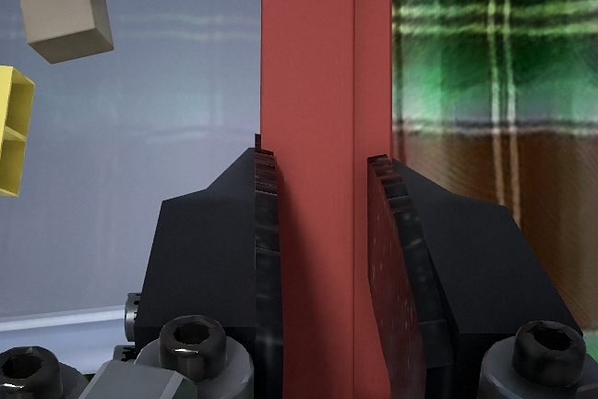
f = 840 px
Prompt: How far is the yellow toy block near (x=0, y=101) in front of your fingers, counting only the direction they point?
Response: 6.4 inches

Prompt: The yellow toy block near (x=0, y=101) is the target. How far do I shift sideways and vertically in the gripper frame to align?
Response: 4.0 inches left; 1.8 inches down

